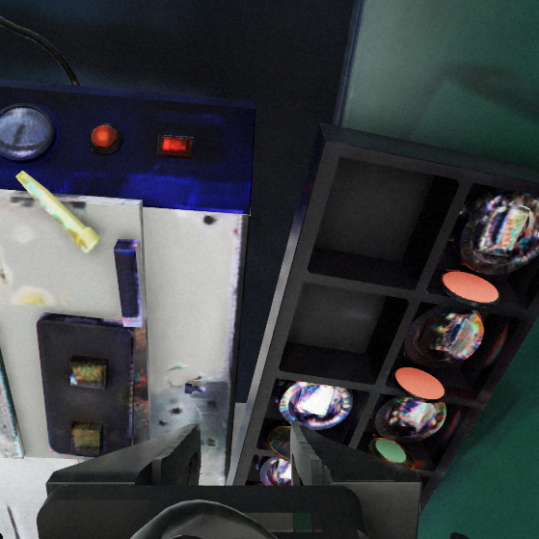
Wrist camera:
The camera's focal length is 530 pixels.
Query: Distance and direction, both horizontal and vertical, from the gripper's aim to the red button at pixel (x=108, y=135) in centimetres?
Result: Just 9.9 centimeters to the left and 10.9 centimeters up.
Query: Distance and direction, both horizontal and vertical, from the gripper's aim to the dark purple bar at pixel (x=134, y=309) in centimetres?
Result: Just 7.5 centimeters to the left and 0.4 centimeters up.
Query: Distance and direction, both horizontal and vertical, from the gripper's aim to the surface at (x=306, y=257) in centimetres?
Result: Just 2.8 centimeters to the right and 4.9 centimeters up.
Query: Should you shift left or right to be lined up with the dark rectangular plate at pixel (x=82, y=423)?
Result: The dark rectangular plate at pixel (x=82, y=423)? left.
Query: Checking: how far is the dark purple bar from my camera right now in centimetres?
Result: 33.6 centimeters from the camera.
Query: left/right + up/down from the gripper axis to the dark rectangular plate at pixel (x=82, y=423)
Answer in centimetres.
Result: The in-plane displacement from the gripper axis to the dark rectangular plate at pixel (x=82, y=423) amounts to 12.8 centimeters to the left and 9.6 centimeters down.
